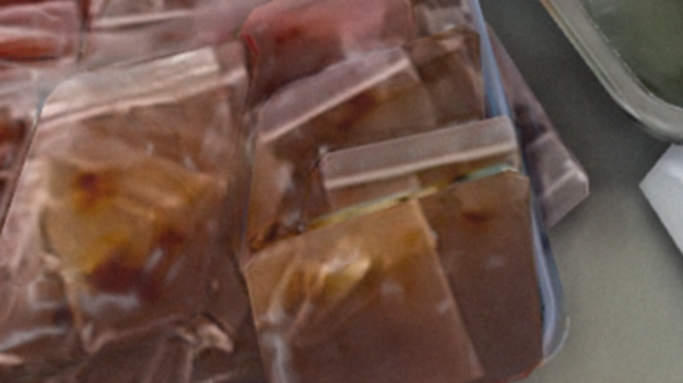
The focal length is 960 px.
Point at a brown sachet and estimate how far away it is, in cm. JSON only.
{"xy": [375, 289], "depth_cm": 33.0}
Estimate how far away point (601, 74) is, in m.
0.366
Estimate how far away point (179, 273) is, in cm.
34.0
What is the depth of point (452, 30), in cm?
35.1
